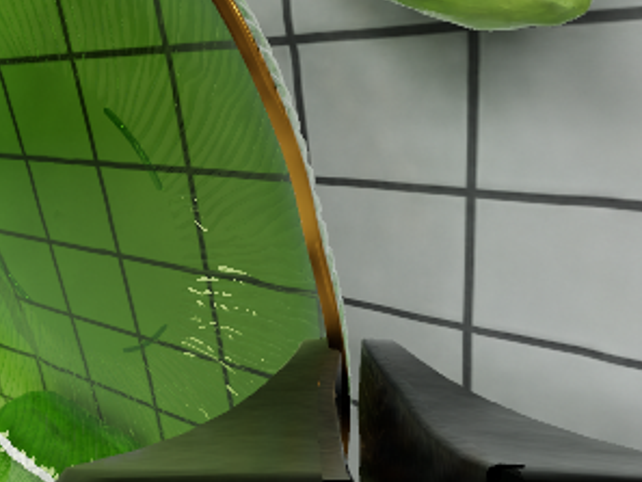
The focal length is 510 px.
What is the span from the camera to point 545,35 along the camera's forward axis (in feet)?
0.345

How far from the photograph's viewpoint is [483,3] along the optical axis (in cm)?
7.7

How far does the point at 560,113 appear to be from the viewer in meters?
0.111

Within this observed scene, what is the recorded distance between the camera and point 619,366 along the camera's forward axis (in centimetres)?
12.8

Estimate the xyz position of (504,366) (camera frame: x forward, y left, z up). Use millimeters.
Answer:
(143, -50, -34)

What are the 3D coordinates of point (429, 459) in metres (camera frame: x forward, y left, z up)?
(0.051, -0.010, -0.021)

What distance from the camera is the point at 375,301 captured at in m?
0.157

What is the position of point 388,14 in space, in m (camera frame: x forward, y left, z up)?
(0.118, -0.015, 0.053)

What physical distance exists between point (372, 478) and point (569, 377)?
0.077 meters

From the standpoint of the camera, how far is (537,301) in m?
0.132

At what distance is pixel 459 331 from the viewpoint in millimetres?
146

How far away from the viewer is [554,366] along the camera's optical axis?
0.447 feet

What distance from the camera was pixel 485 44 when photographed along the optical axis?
0.112 m
